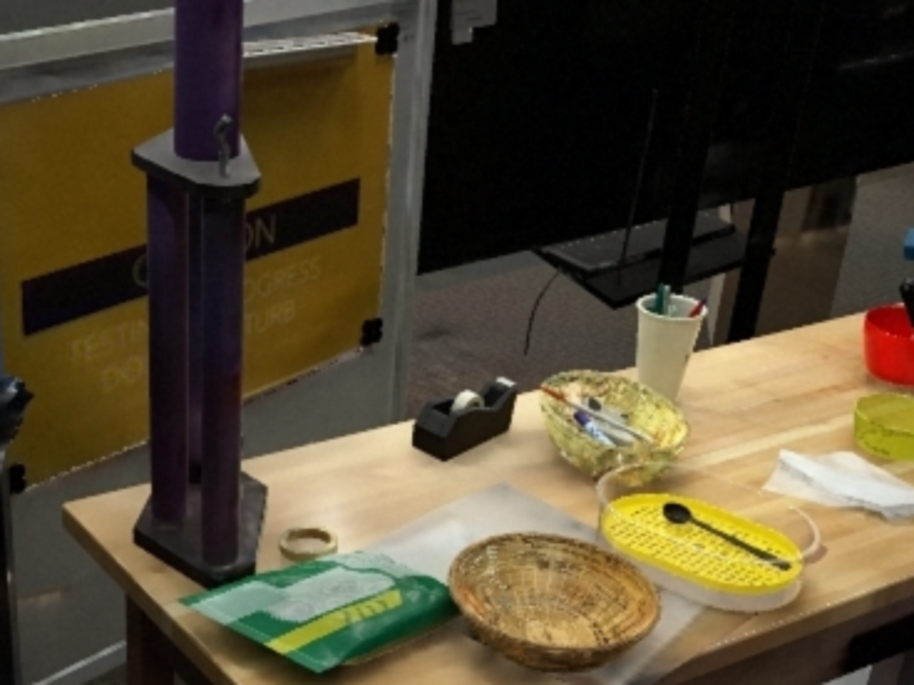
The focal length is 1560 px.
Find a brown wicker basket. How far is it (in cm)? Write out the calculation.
Position in the image: (565, 564)
Endpoints: (447, 580), (655, 626)
Size in the image = sqrt((655 - 447)^2 + (626 - 580)^2) = 213 px
Actual size: about 21.4 cm
Depth = focal length * actual size / size in the image = 1560 * 21.4 / 213 = 156.7 cm
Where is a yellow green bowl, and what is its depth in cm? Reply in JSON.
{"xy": [885, 435], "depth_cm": 200.2}
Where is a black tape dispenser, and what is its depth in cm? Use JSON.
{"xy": [468, 413], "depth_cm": 196.2}
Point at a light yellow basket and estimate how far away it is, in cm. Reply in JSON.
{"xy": [567, 435], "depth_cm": 193.5}
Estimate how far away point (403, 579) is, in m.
1.627
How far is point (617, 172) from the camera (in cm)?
329.3
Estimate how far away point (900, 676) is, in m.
2.857
